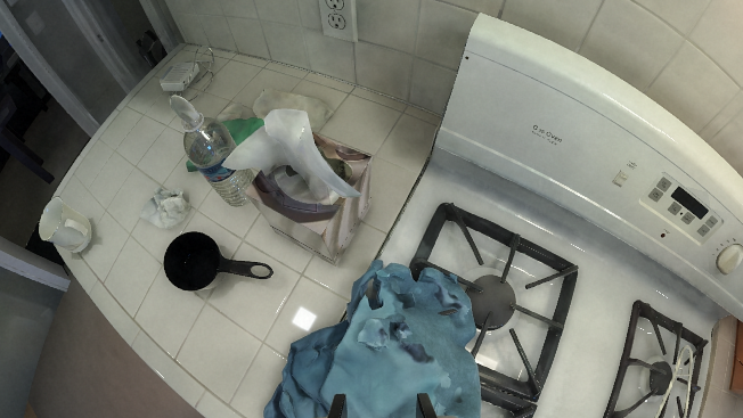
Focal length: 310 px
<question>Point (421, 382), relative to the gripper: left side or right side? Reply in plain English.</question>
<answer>Right for point (421, 382).</answer>
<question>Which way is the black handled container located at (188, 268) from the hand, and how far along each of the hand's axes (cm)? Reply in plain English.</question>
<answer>You'd move 29.6 centimetres left, 6.0 centimetres up and 25.9 centimetres forward.</answer>
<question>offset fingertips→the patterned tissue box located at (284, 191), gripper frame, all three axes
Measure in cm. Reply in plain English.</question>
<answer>10.3 centimetres left, 15.8 centimetres up and 15.3 centimetres forward from the fingertips.</answer>
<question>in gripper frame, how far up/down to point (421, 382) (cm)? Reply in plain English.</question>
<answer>The up/down offset of point (421, 382) from the tool axis, in gripper coordinates, is 4.7 centimetres down.</answer>
